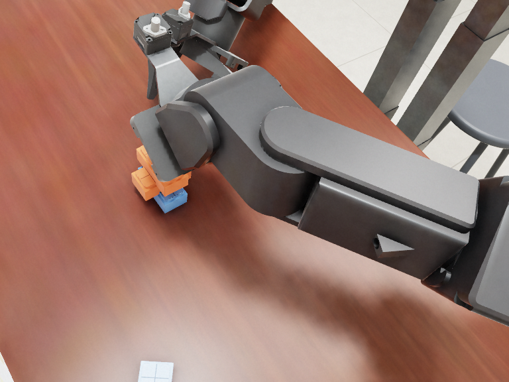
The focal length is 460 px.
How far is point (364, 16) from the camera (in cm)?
210.6
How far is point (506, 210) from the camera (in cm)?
26.9
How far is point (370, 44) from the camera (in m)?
2.00
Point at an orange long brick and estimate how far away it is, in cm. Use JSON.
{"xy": [143, 175], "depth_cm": 54.2}
